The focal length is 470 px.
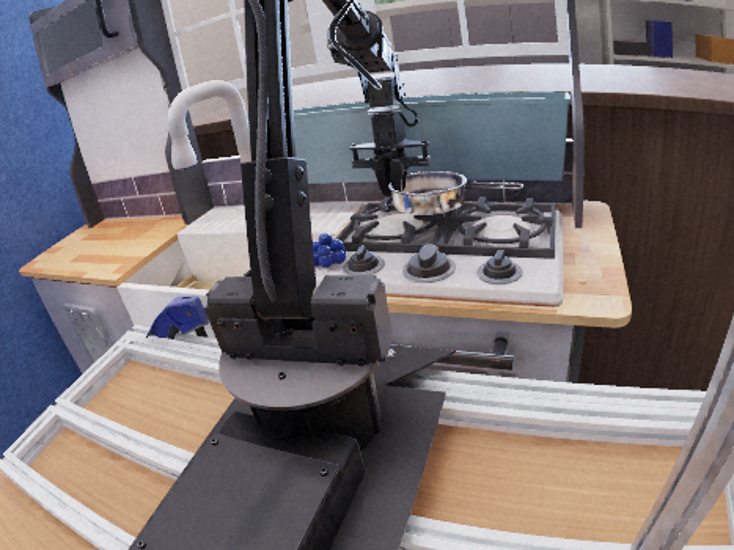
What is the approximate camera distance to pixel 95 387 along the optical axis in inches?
16.74

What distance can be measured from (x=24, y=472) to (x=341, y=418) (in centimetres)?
30.5

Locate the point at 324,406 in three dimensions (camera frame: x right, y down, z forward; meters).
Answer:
(-0.023, 0.071, 0.246)

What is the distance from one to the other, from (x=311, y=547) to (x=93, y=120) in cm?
95.8

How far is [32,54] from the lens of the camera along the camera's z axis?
0.801 m

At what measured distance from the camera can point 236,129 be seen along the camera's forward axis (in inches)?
26.77

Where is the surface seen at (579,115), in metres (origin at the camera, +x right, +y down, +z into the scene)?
(0.259, -0.195, 0.506)

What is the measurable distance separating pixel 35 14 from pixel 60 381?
855 mm

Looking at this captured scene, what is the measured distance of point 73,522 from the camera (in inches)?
10.33

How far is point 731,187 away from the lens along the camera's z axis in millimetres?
630

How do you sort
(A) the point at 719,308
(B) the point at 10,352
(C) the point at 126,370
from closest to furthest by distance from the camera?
(C) the point at 126,370, (A) the point at 719,308, (B) the point at 10,352

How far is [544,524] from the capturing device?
0.246 metres

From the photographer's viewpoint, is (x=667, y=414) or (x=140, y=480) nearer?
(x=667, y=414)

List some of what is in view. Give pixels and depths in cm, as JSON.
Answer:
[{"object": "stove knob", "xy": [434, 266], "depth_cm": 49.2}, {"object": "silver metal pan", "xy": [442, 186], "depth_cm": 60.7}, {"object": "tap spout", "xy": [241, 131], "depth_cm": 68.1}, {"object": "microwave door", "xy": [87, 21], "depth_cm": 66.3}]

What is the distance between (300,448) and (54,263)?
2.686 ft

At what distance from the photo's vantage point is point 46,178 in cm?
89.7

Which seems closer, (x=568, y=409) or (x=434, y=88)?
(x=568, y=409)

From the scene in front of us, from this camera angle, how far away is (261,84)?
23.5 centimetres
